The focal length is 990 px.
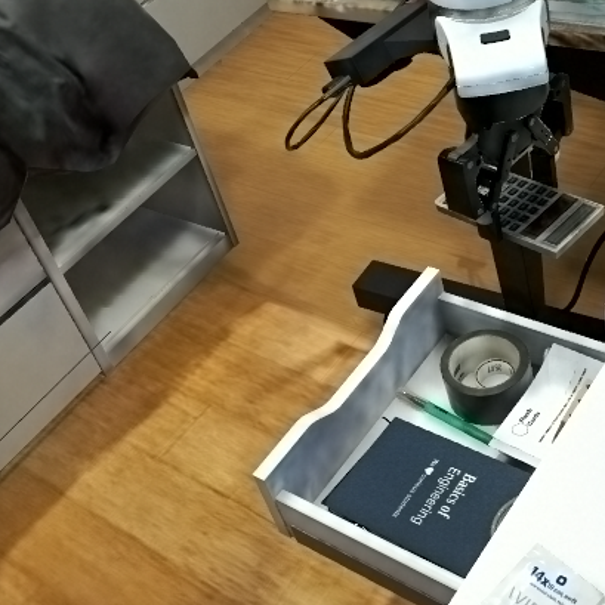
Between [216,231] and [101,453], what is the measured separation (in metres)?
0.574

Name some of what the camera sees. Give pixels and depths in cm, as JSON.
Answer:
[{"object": "grey calculator", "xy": [559, 222], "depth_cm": 80.0}, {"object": "black rimmed round roll", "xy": [469, 354], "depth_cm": 111.1}]

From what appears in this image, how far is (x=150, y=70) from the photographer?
1.830 meters

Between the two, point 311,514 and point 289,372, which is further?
point 289,372

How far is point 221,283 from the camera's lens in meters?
2.153

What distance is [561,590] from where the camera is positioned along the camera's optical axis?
2.116ft

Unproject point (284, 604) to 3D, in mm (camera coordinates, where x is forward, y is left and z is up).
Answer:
(1562, 24, -460)

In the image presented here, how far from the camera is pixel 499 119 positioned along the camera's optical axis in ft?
2.393

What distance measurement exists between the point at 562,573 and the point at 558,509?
1.97 inches

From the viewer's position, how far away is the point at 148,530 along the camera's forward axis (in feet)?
5.687

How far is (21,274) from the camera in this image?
71.07 inches

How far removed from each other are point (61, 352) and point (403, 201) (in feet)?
2.601

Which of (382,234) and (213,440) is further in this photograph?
(382,234)

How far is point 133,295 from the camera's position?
7.001ft

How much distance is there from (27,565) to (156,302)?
1.913 feet

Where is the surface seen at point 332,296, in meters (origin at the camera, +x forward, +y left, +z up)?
(2.032, -0.062, 0.013)

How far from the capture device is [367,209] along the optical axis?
7.245 feet

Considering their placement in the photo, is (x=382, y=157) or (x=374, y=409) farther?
(x=382, y=157)
